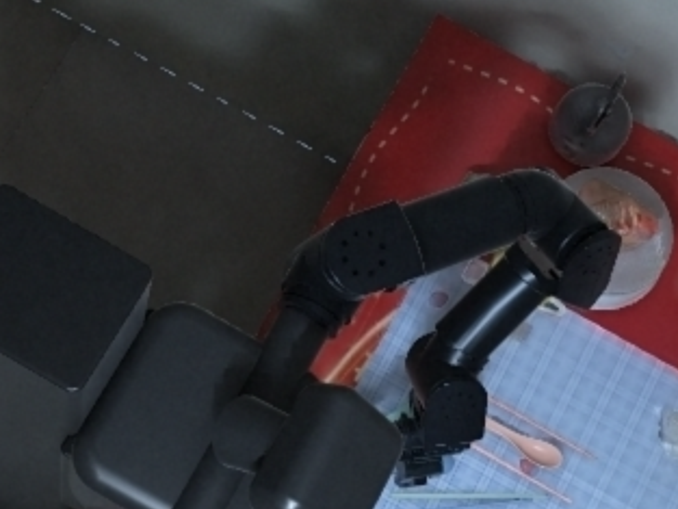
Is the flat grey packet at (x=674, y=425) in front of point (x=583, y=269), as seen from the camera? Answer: no
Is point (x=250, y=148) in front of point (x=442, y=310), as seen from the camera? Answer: no
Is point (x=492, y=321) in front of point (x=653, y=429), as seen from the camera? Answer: yes
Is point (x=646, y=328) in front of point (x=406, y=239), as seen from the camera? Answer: no
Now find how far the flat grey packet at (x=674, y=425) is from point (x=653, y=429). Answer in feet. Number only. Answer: 0.1
